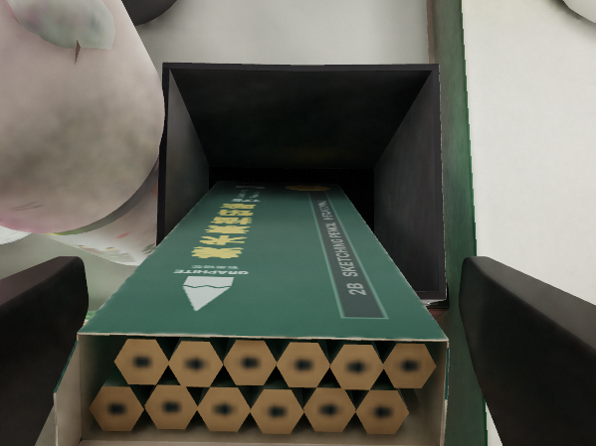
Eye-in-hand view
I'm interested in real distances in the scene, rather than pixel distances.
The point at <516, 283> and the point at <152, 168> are 100 mm apart.
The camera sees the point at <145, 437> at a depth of 87 mm.
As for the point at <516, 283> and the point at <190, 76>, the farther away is the point at <190, 76>.
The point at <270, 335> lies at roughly 84 mm from the camera.
